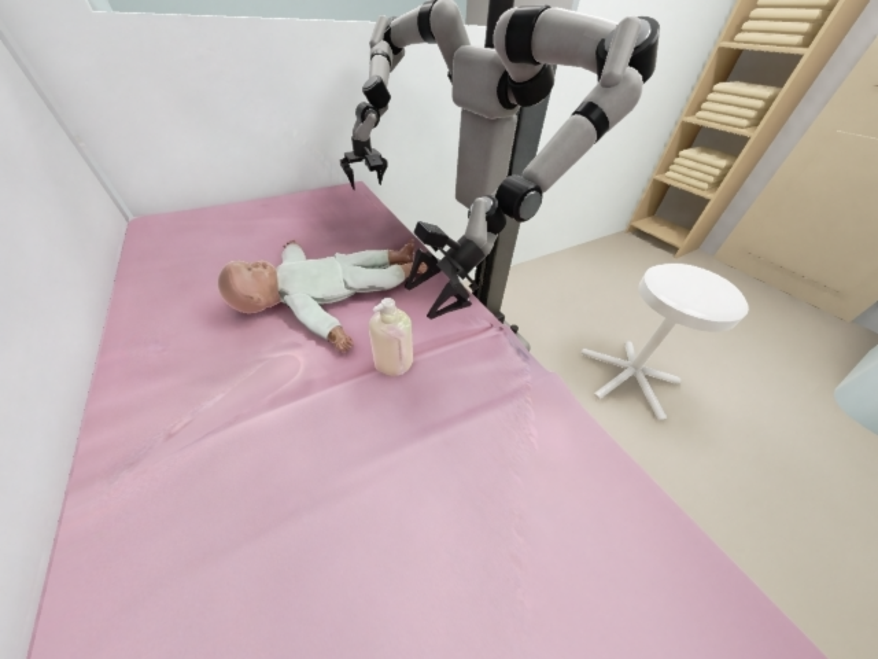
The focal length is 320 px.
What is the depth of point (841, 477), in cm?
129.8
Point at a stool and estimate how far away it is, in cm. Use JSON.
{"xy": [679, 287], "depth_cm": 119.2}
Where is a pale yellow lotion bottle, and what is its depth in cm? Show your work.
Location: (391, 330)
Opposite edges: (370, 338), (411, 335)
Span in the image = sqrt((411 - 370)**2 + (338 - 335)**2) = 41 px
True span ~ 7.5 cm
Distance = focal length * true span / span in the image = 320 * 7.5 / 41 = 58.5 cm
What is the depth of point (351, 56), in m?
1.113
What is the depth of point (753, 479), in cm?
127.7
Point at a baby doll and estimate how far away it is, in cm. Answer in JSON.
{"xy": [261, 278], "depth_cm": 72.3}
